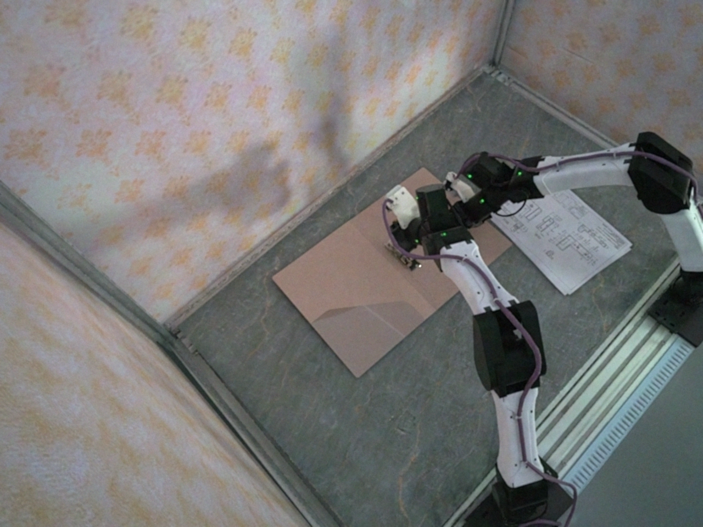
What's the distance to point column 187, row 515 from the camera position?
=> About 43.3cm
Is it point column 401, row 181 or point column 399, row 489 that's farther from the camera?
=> Point column 401, row 181
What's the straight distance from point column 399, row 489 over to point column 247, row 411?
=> About 37.1cm
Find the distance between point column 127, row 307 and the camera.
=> About 102.9cm
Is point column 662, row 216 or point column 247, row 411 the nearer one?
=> Point column 662, row 216
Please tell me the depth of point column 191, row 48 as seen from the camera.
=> About 78.2cm
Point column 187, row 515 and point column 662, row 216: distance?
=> About 92.1cm
